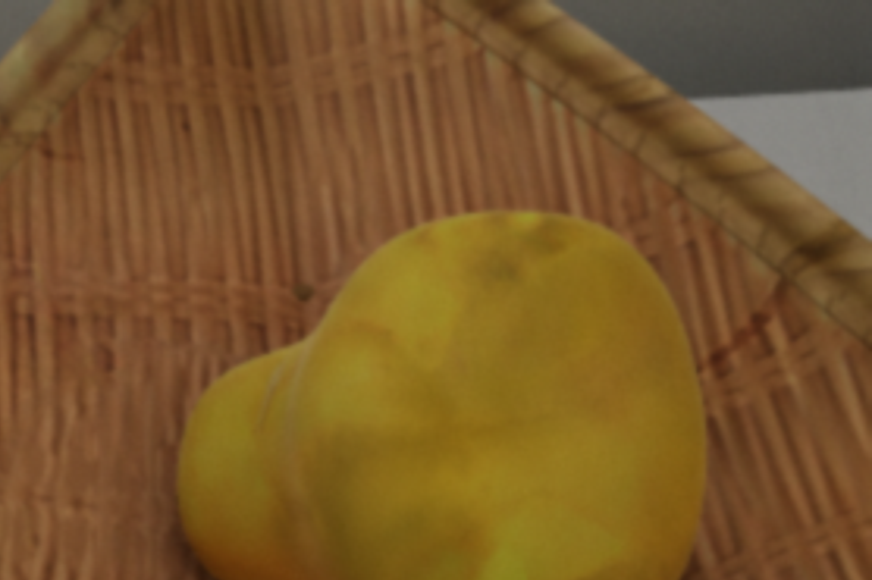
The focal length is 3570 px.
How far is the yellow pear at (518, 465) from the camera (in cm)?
51.8
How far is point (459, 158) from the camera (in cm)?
60.8
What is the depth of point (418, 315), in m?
0.509
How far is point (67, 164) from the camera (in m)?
0.606
